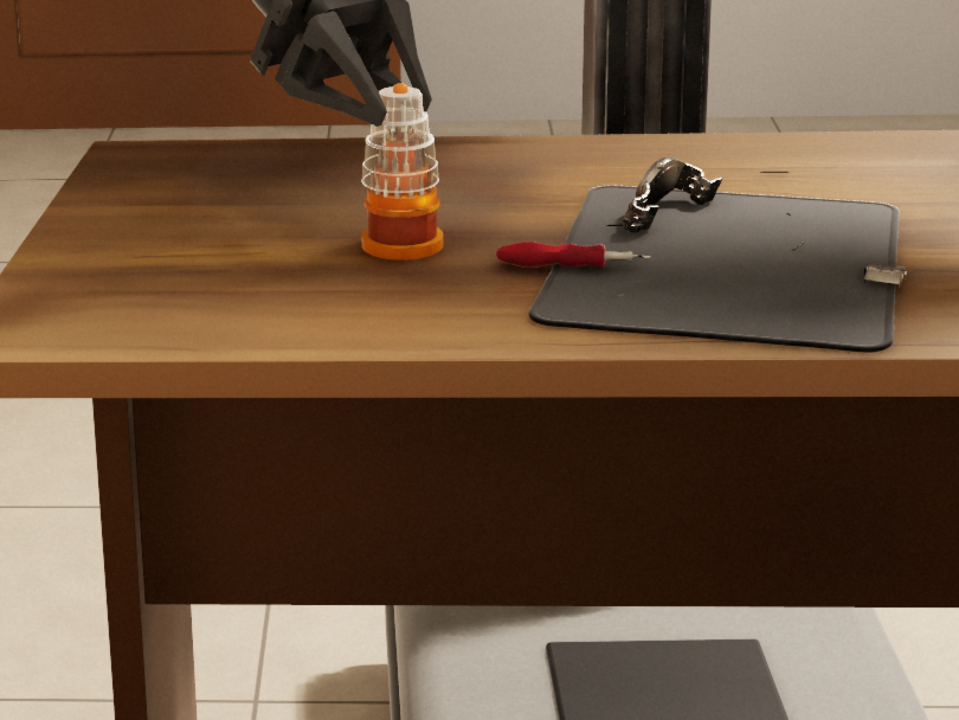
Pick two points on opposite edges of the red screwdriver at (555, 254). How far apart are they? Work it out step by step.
Actual size ≈ 9.0 cm
Endpoints: (496, 254), (633, 254)
Size in the image = 633 − 496 = 137 px
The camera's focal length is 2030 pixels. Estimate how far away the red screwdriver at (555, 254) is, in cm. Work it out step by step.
Distance from the camera = focal length × actual size ÷ size in the image = 2030 × 9.0 ÷ 137 = 133.4 cm
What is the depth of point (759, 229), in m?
1.392
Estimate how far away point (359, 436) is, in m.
1.406
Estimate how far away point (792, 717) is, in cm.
179.6
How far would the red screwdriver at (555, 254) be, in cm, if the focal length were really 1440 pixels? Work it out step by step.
Distance from the camera = focal length × actual size ÷ size in the image = 1440 × 9.0 ÷ 137 = 94.6 cm
